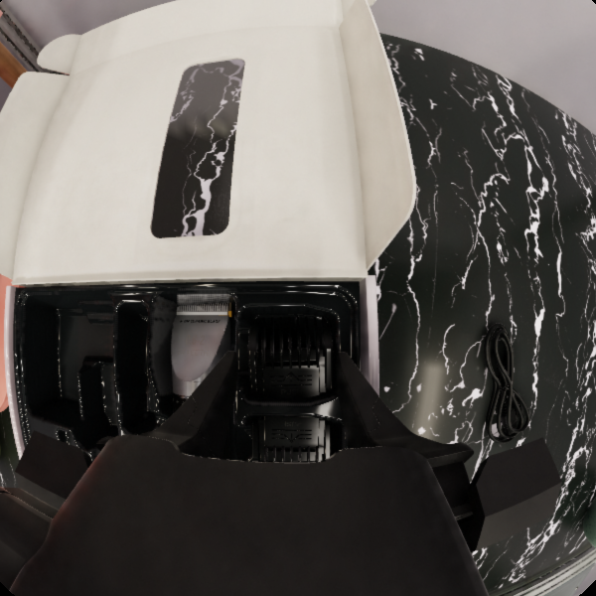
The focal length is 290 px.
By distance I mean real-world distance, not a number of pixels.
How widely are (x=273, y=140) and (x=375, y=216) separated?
7.7 centimetres

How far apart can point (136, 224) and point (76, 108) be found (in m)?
0.15

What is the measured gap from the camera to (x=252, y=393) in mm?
158

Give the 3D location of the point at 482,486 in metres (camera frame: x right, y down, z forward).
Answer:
(0.051, 0.053, 0.056)

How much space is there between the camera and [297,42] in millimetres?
157

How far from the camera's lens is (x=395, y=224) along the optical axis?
11.0 centimetres

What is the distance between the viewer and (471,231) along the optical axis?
215mm

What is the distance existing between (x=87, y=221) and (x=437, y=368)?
0.28 m

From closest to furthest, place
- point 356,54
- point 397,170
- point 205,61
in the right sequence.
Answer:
1. point 397,170
2. point 356,54
3. point 205,61

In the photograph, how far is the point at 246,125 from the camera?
0.15m

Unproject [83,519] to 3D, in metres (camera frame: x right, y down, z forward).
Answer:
(-0.020, 0.021, 0.016)

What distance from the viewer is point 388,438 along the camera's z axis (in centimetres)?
8.6

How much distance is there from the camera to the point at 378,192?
125mm

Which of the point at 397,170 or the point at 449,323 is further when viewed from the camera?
the point at 449,323

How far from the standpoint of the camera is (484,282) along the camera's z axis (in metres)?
0.21

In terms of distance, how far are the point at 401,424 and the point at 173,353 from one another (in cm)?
13.6

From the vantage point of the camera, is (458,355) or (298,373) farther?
(458,355)

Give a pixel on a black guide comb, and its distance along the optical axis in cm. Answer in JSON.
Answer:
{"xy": [279, 378], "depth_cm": 15.6}
